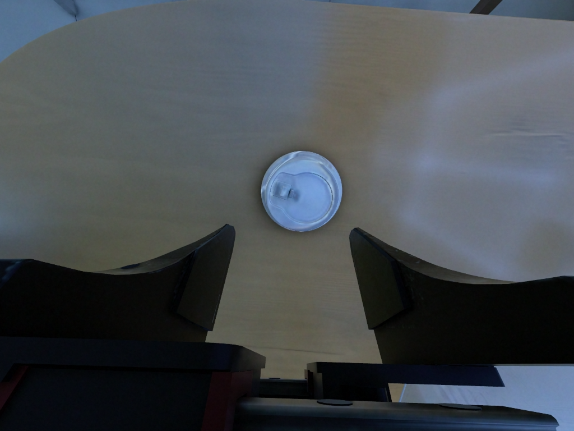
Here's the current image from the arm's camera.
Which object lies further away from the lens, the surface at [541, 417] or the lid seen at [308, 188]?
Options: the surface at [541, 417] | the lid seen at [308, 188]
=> the lid seen at [308, 188]
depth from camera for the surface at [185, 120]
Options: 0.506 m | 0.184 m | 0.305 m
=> 0.184 m
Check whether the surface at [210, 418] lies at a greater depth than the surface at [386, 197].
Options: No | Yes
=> No
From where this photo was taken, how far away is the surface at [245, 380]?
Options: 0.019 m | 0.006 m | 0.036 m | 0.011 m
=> 0.036 m
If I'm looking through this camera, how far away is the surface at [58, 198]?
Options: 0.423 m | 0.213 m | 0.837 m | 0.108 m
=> 0.213 m
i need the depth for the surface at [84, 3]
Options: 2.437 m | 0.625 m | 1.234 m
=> 0.625 m
